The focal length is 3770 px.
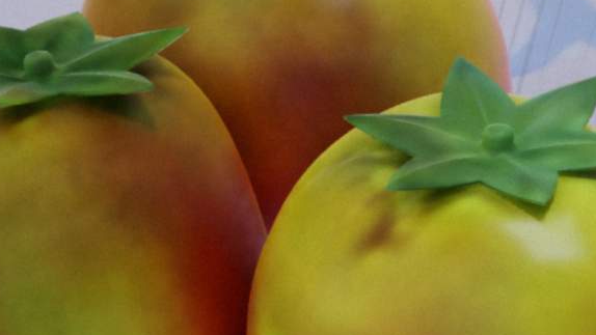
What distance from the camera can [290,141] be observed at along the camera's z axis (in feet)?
1.89

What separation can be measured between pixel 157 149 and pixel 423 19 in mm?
65

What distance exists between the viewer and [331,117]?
22.65 inches

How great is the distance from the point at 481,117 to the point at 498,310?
39mm

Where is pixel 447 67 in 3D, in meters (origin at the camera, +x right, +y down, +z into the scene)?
(0.023, -0.015, 0.583)

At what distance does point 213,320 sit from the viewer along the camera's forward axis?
0.54 meters

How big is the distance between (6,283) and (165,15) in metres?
0.08

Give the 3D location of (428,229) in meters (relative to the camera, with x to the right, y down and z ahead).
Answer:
(0.017, 0.008, 0.500)

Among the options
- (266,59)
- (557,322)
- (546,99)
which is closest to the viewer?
(557,322)

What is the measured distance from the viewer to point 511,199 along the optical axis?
502mm

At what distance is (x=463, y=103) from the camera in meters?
0.52

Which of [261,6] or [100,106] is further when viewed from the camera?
[261,6]

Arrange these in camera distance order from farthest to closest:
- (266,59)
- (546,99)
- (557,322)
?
(266,59), (546,99), (557,322)

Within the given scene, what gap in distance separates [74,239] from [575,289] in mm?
73

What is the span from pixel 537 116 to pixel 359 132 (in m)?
0.03

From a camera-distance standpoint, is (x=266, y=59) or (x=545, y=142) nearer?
(x=545, y=142)

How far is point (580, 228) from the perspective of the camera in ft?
1.63

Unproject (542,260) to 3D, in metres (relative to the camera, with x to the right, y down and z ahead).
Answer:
(0.032, 0.012, 0.494)

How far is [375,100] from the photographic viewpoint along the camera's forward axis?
22.68 inches

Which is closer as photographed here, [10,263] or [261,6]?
[10,263]

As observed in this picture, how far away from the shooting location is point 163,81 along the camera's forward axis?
549 mm

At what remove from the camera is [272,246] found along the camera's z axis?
523 mm

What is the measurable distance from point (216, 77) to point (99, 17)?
0.099 feet
